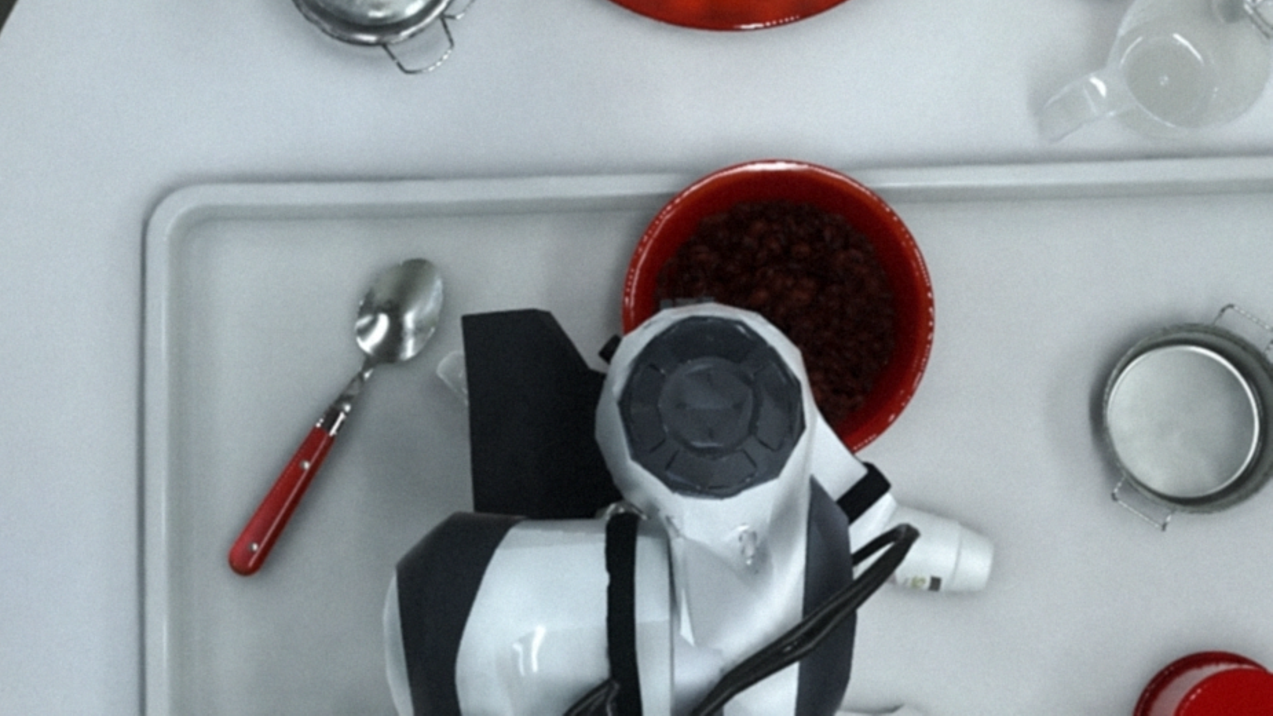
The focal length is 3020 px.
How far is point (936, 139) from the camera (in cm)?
165.0
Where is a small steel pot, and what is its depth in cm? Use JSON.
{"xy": [1210, 417], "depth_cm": 161.6}
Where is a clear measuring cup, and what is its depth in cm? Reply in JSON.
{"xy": [1175, 32], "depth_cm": 165.9}
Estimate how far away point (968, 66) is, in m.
1.658
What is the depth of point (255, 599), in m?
1.594
